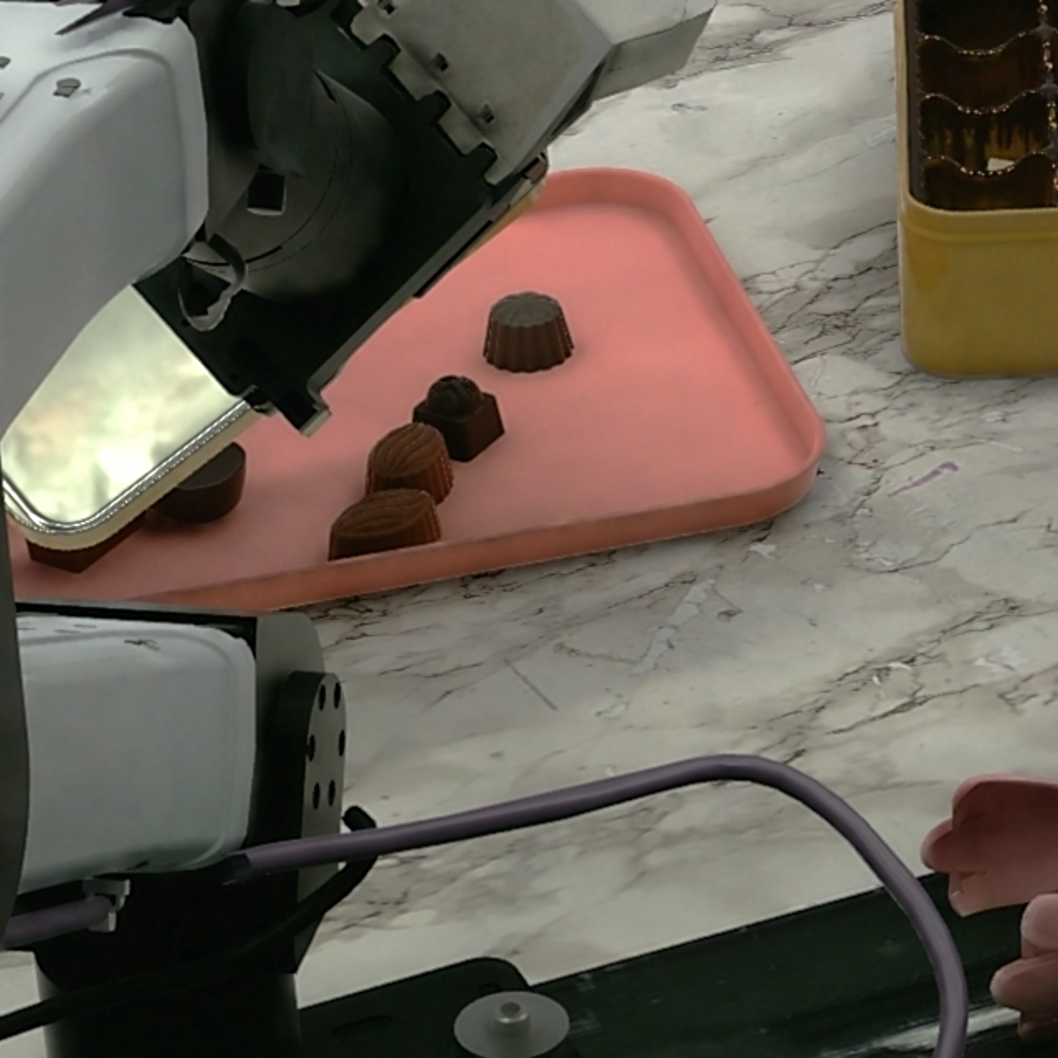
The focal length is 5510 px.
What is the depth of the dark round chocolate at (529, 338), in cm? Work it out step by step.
Actual size ~ 2.7 cm
Opposite edges: (529, 290), (529, 373)
Size in the image = 373 - 290 = 83 px
Depth = focal length * actual size / size in the image = 5510 * 2.7 / 83 = 179.2 cm
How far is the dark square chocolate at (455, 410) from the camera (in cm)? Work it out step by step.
Actual size ~ 2.6 cm
Opposite edges: (429, 386), (490, 444)
Size in the image = sqrt((490 - 429)**2 + (444 - 386)**2) = 84 px
Depth = focal length * actual size / size in the image = 5510 * 2.6 / 84 = 170.5 cm
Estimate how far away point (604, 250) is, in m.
1.79
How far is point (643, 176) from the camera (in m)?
1.81
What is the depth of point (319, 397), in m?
1.41
